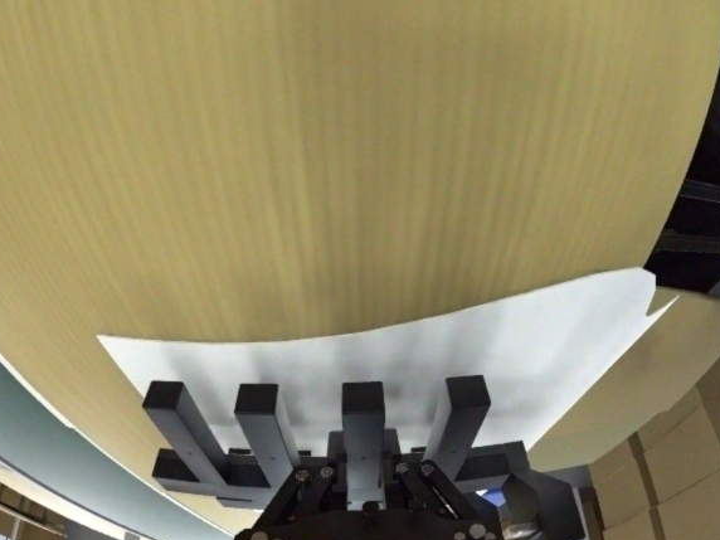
Input: Depth of the black rack seen at (x=270, y=436) from the viewer? I need it in cm.
Output: about 14.0 cm
Input: Is the spot at pixel (x=195, y=62) farther from the camera than the spot at pixel (x=267, y=355), or is it the other way around?
Output: the spot at pixel (x=267, y=355)
Input: I'd like the distance from the camera to the spot at pixel (x=397, y=376). I need it in cm.
Output: about 16.8 cm
Input: Find the depth of the spot at pixel (x=339, y=67). I need it in cm.
Output: about 8.3 cm
Input: What is the distance between the spot at pixel (x=397, y=376) and the black rack seen at (x=270, y=436), measured point to point? I need it in cm.
Output: about 6.3 cm
